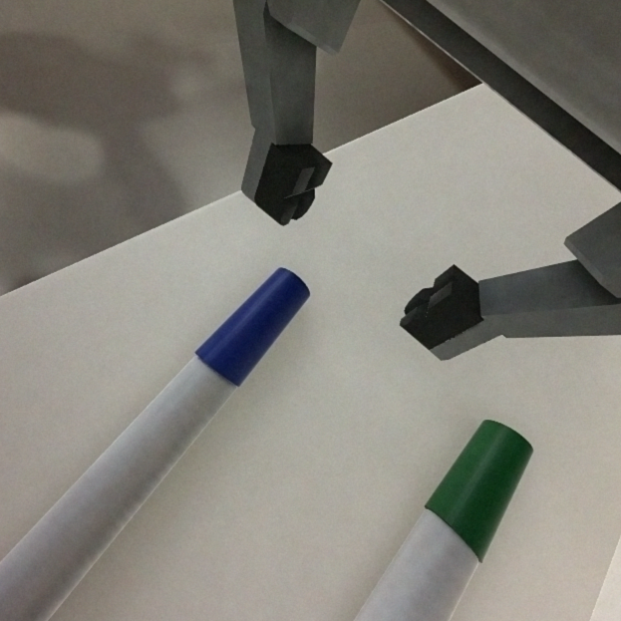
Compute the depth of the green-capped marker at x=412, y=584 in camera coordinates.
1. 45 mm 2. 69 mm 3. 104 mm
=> 2
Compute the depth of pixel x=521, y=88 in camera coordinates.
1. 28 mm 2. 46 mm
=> 2
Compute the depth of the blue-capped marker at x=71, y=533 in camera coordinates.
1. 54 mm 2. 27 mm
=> 1
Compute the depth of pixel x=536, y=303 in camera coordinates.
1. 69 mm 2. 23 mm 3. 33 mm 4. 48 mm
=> 4
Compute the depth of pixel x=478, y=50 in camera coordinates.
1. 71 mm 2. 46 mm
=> 2
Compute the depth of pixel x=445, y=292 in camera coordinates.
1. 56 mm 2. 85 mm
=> 1
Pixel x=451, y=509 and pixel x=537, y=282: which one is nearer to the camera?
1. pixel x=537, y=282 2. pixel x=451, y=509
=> 1
